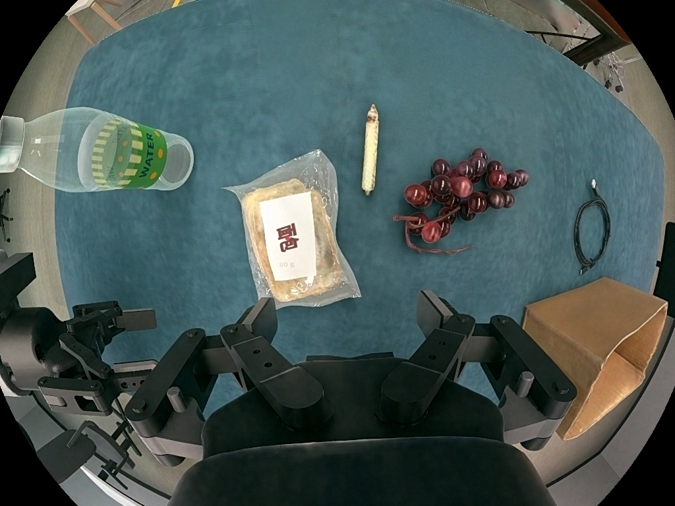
the depth at the clear water bottle near x=115, y=151?

about 0.116 metres

the depth at the grapes near x=450, y=201?

about 0.232 metres

the depth at the bread near x=281, y=242?

about 0.210 metres

the depth at the cream-white cylinder near x=371, y=136?

about 0.225 metres

the depth at point x=573, y=101?

about 0.210 metres

the depth at point x=160, y=266?

about 0.269 metres

How far into the scene is point x=169, y=61, counting from the camera?

about 0.213 metres

Is point x=115, y=78 less than 0.15 metres away from where the picture was taken?

no

